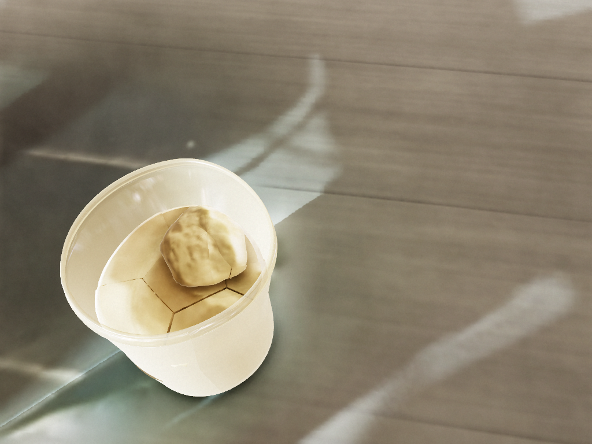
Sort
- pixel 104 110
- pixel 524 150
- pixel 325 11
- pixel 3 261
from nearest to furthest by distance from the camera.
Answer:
1. pixel 3 261
2. pixel 524 150
3. pixel 104 110
4. pixel 325 11

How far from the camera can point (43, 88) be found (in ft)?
1.789

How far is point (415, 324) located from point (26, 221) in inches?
14.55

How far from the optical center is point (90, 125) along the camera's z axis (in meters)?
0.514

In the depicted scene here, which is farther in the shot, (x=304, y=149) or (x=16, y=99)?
(x=16, y=99)

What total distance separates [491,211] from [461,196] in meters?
0.030

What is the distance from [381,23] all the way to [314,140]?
0.219 m

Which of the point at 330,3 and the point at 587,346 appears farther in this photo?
the point at 330,3

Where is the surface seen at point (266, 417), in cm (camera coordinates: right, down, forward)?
(-2.2, 14.5, 34.8)

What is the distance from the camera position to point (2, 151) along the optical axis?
0.493 m

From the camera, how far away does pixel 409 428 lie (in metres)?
0.345

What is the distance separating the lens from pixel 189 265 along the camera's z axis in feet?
0.882

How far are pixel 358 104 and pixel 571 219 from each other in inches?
9.56

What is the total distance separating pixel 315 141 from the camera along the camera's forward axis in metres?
0.496

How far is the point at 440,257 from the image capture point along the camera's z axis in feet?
1.372

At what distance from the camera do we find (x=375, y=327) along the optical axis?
1.263ft

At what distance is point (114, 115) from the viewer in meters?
0.522

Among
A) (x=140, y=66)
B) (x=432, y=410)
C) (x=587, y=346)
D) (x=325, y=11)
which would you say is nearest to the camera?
(x=432, y=410)

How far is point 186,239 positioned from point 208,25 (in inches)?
16.72

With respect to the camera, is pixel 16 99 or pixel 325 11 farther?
pixel 325 11

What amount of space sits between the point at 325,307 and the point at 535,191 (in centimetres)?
24.0

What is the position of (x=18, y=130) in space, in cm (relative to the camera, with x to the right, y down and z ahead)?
(-30.2, -9.9, 50.9)

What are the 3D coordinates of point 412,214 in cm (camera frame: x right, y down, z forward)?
(11.0, -0.7, 44.4)
